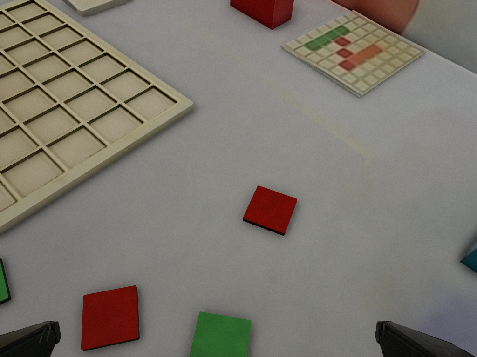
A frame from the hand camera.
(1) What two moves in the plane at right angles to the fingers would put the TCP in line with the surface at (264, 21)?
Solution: Right 1.1 in, then up 4.4 in.
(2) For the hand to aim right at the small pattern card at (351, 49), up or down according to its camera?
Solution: Up.
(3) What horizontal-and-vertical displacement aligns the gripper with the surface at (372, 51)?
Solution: Right 4.7 in, then up 3.3 in.
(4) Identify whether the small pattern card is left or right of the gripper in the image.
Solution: Right.
